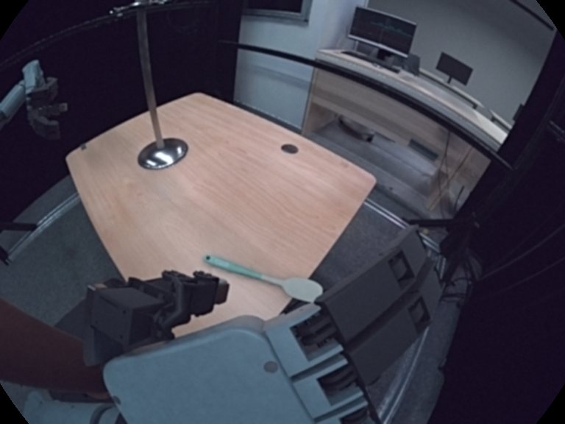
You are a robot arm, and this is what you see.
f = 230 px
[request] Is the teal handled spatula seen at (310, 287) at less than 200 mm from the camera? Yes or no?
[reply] no
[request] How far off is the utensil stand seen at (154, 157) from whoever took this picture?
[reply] approximately 503 mm
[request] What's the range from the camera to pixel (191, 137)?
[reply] approximately 603 mm
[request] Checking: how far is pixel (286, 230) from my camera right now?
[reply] approximately 435 mm
